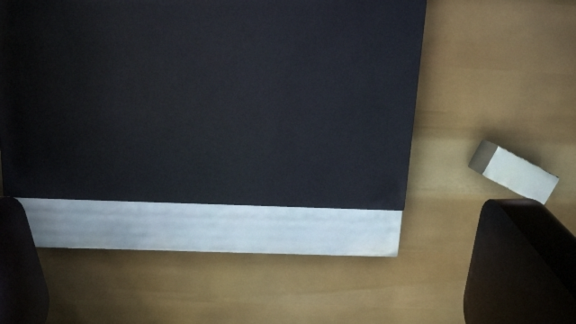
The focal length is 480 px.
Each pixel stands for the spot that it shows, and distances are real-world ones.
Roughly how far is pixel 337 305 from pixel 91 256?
0.109 m

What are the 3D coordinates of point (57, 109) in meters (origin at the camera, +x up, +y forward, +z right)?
(0.019, 0.171, -0.082)

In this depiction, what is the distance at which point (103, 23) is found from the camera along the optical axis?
166 mm

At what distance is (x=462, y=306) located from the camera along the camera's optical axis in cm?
21.9

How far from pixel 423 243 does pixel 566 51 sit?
3.89 inches

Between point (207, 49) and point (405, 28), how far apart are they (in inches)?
2.78

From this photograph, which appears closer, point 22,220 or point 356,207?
point 22,220

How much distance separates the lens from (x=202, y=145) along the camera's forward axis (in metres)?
0.176

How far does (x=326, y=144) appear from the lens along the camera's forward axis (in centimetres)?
17.9

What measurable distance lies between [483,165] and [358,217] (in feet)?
0.181

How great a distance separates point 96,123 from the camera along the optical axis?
0.565ft

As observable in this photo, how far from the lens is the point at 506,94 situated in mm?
200

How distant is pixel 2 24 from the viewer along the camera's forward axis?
0.164 metres

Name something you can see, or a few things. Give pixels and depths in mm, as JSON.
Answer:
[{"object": "white eraser", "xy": [502, 171], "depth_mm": 191}]

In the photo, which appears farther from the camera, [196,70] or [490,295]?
[196,70]

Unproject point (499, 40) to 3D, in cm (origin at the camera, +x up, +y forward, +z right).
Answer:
(4.9, 19.5, 8.6)

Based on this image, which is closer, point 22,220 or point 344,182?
point 22,220

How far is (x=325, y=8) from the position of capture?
0.169 metres
